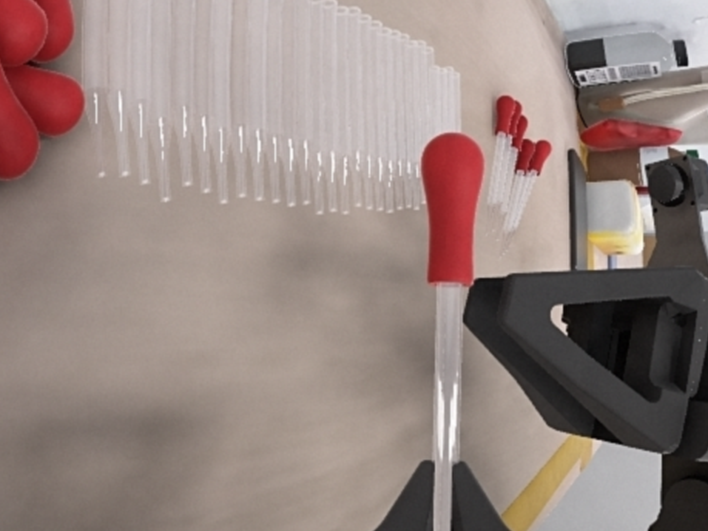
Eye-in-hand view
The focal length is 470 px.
### Estimate depth: the glass tube at (x=303, y=85).
(A) 0.170m
(B) 0.091m
A

### Which object lies further away from the lens, the bottle at (x=653, y=62) or the dropper at (x=451, y=218)?
(A) the bottle
(B) the dropper
A

### Which object has the greater depth, pixel (x=39, y=402) or pixel (x=619, y=320)?
(A) pixel (x=39, y=402)
(B) pixel (x=619, y=320)
B

### Quick sanity check: pixel (x=219, y=493) more than 0.2m out from the camera?
(A) No
(B) Yes
A

